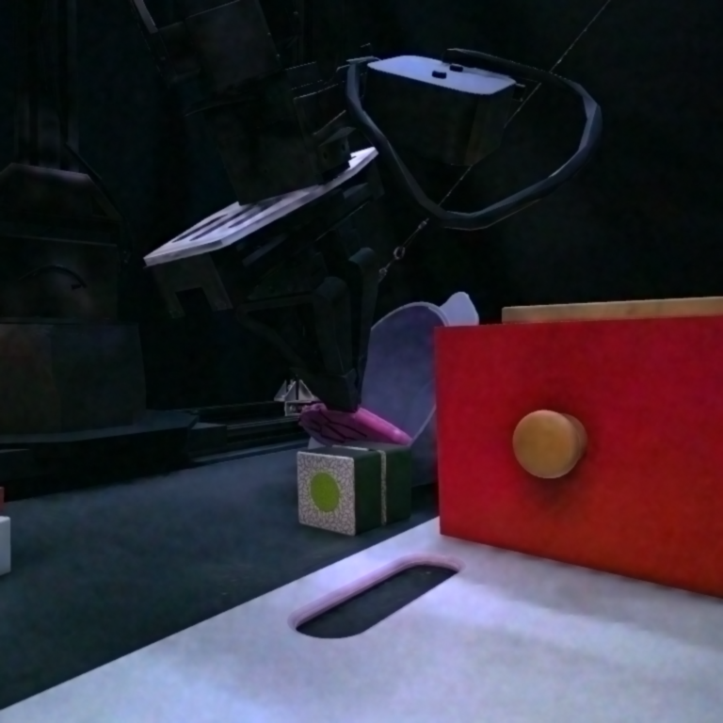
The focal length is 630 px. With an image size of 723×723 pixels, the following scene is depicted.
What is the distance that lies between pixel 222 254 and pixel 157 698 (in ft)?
0.48

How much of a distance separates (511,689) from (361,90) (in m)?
0.21

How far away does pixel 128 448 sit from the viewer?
41.7cm

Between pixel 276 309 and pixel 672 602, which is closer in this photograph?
pixel 672 602

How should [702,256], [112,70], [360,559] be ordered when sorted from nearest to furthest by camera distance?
[360,559]
[702,256]
[112,70]

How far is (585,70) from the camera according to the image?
2.209ft

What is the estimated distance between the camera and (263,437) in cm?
59.0

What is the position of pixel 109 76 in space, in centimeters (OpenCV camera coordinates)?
(-27.3, -30.9, 68.7)

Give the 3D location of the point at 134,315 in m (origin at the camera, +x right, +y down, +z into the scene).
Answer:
(-0.247, -0.050, 0.688)

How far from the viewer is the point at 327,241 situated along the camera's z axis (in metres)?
0.31

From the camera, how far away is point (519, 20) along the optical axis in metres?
0.71

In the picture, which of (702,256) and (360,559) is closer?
(360,559)

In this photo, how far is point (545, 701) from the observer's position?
145 millimetres

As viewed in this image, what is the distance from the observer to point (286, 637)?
0.580ft

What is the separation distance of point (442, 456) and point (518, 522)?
0.04 m

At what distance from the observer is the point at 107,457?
1.327 feet

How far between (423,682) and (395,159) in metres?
0.15
